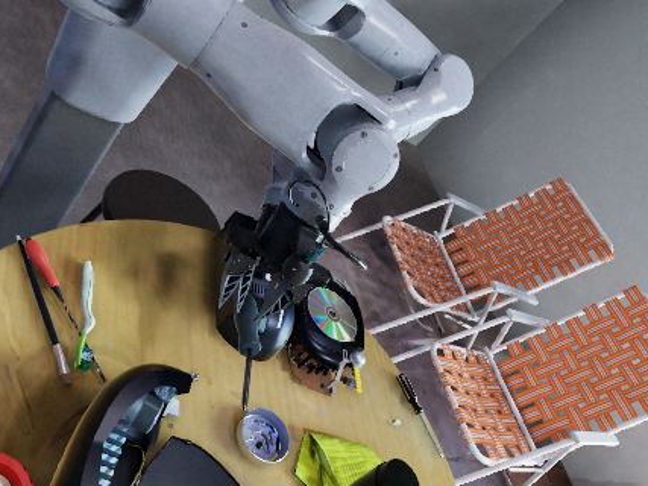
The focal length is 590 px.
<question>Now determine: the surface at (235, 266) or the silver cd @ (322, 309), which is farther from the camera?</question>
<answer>the silver cd @ (322, 309)</answer>
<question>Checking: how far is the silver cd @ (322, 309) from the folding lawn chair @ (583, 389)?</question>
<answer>1570 mm</answer>
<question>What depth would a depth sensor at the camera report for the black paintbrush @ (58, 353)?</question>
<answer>784 mm</answer>
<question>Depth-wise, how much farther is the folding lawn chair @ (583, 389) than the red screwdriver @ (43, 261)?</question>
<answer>1394 mm</answer>
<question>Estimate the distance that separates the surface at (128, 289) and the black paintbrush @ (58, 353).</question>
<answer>173 mm</answer>
